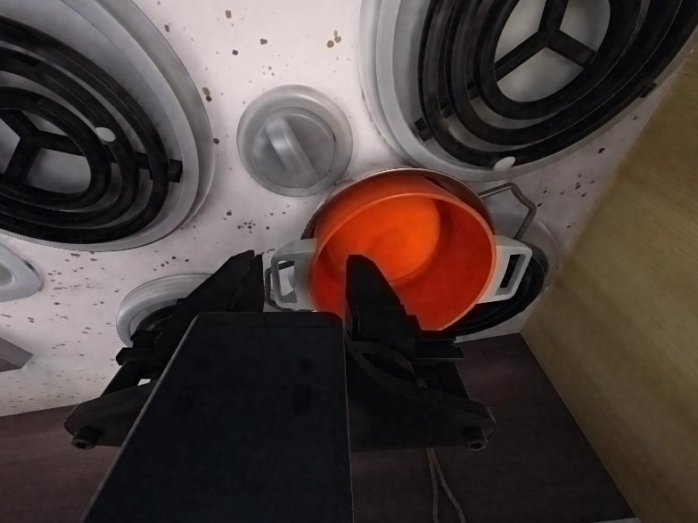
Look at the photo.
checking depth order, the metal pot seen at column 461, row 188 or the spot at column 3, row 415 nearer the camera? metal pot seen at column 461, row 188
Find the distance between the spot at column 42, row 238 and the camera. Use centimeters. 12.5
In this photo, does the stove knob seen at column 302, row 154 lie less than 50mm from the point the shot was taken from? no
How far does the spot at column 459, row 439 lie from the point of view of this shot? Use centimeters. 7.6
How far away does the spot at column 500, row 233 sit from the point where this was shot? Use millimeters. 179
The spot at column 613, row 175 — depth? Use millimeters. 173
